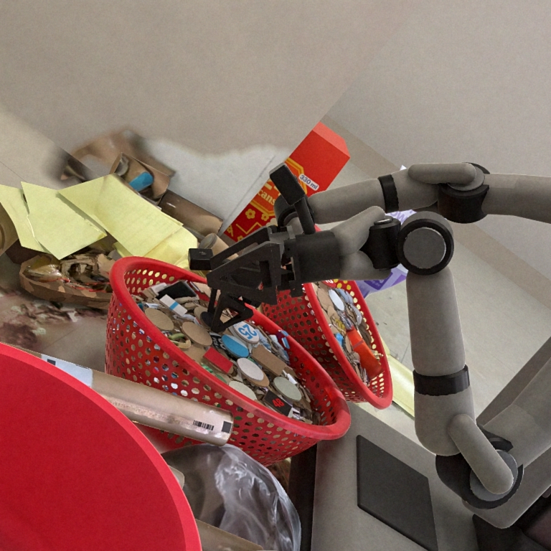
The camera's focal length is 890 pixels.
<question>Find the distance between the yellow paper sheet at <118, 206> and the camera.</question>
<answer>About 6.2 ft.</answer>
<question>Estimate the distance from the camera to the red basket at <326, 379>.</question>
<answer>About 5.3 ft.</answer>
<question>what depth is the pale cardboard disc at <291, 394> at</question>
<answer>About 5.1 ft.</answer>
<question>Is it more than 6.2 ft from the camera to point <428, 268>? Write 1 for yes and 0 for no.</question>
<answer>0</answer>
